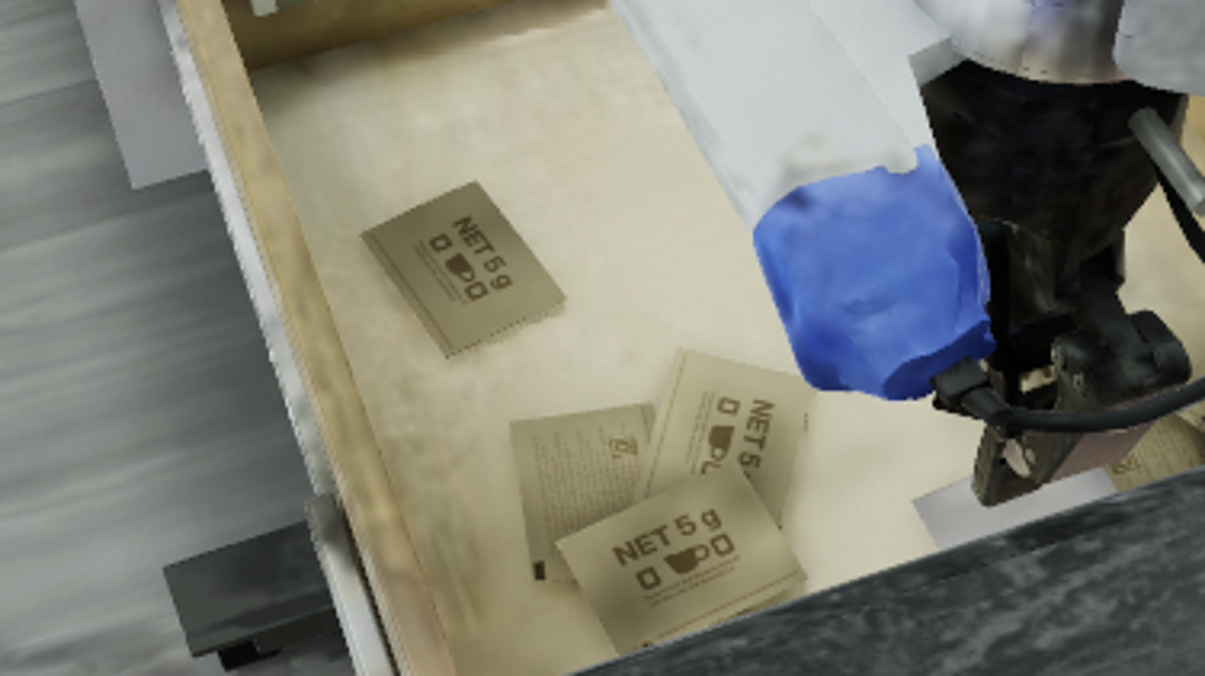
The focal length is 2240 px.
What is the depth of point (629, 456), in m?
0.702
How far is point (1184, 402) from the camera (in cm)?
45.9
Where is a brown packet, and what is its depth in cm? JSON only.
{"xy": [751, 427], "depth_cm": 70.6}
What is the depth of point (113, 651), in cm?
150.0
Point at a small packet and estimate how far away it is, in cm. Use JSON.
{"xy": [597, 478], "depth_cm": 69.9}
